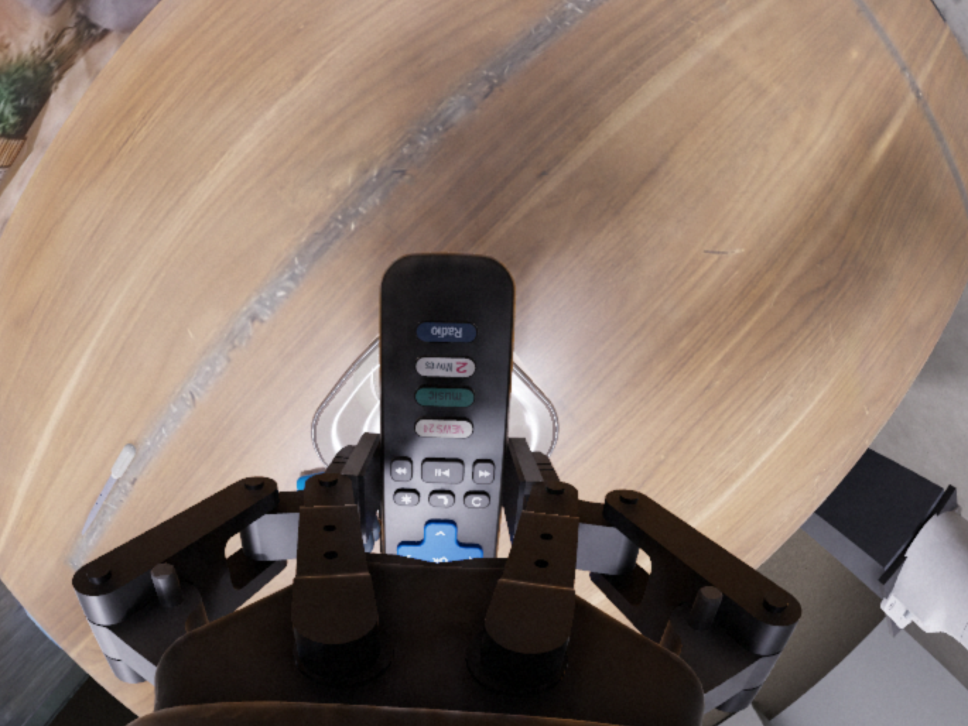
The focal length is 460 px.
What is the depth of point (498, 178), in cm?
27.8
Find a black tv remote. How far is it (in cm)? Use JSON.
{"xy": [445, 482], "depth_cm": 13.9}
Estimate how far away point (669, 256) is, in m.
0.281
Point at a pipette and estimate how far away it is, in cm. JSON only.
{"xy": [126, 451], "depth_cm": 31.8}
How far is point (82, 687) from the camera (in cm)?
104.7
